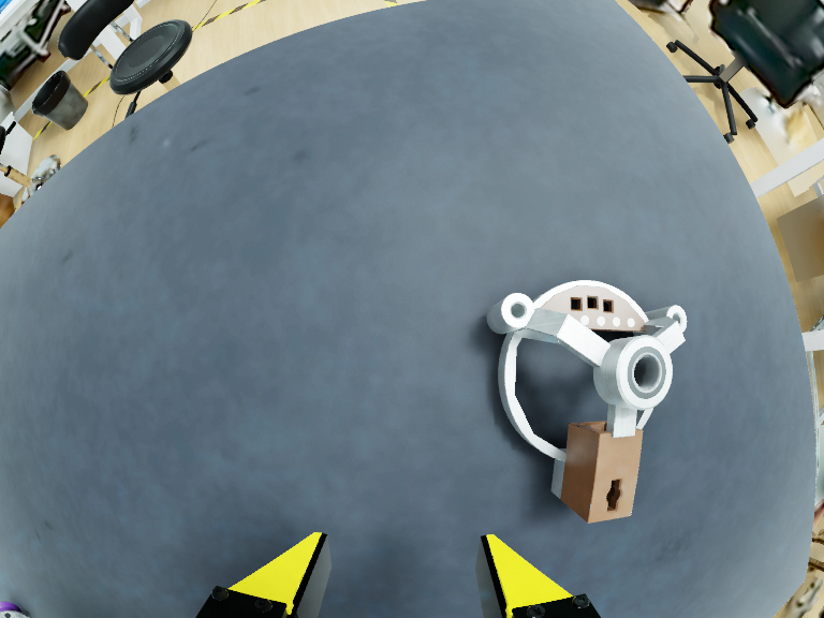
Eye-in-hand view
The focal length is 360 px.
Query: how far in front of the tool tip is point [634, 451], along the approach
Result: 2.8 cm forward.
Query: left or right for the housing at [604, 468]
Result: Right, I think.
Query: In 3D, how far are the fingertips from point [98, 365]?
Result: I'd put it at 22.8 cm.
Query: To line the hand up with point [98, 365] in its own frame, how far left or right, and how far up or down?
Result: Move 21.2 cm to the left and 2.8 cm up.
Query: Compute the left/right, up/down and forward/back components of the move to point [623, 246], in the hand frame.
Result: 13.4 cm to the right, 10.3 cm up and 10.5 cm forward.
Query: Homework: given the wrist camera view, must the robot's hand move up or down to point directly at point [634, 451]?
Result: The gripper should go up.
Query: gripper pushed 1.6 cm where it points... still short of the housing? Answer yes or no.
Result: Yes
